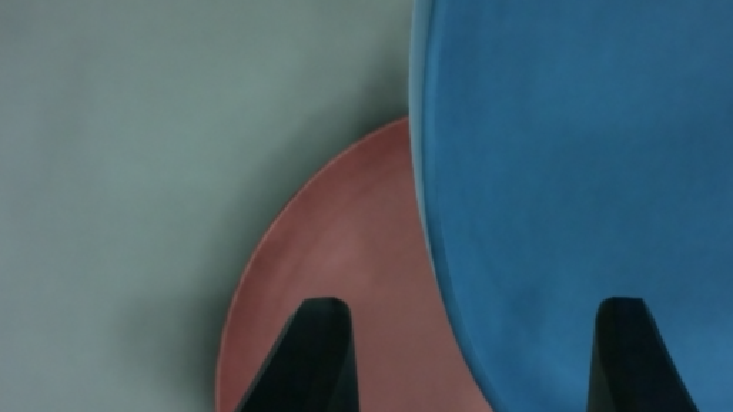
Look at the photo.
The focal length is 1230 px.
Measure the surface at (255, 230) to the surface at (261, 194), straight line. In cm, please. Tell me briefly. I'd say 1.3 cm.
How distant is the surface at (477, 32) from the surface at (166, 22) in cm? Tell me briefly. My estimate is 28.6 cm.
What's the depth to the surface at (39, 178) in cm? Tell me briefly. Maybe 43.7 cm.
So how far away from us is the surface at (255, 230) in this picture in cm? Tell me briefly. About 43.4 cm.
